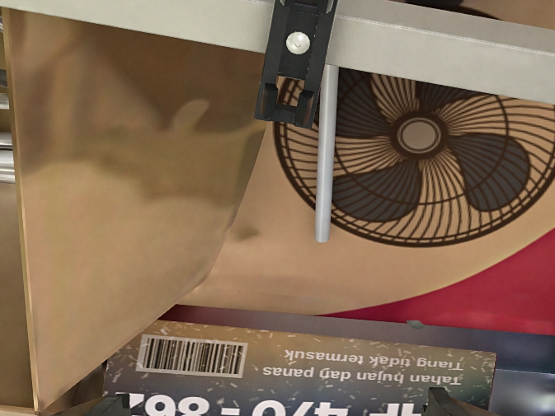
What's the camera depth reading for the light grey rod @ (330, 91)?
16.7 inches
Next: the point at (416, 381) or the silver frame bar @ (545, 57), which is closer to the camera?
the silver frame bar @ (545, 57)
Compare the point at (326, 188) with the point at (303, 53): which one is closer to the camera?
the point at (303, 53)
